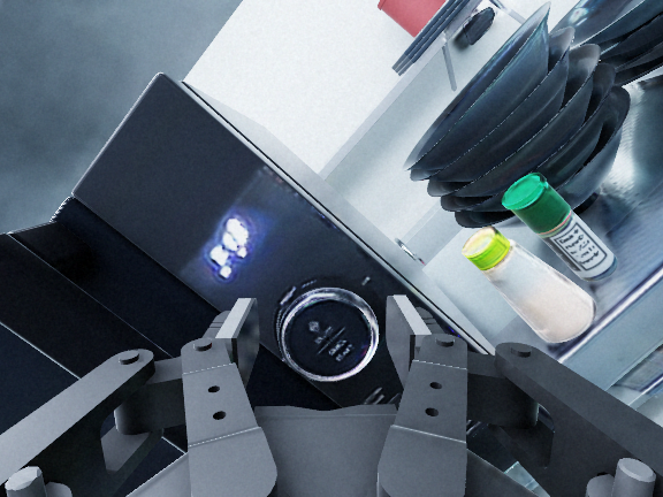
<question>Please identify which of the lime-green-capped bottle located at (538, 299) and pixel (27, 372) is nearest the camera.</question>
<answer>Pixel (27, 372) is in front.</answer>
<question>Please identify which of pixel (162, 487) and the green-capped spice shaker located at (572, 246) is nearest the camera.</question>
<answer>Pixel (162, 487) is in front.</answer>
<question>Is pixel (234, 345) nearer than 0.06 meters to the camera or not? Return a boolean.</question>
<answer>false</answer>
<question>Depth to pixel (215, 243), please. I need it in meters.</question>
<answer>Somewhere near 0.17 meters.</answer>
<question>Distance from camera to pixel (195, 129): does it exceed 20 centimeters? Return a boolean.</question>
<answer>false</answer>
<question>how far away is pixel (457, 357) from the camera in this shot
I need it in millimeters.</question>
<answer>About 101 millimeters.</answer>
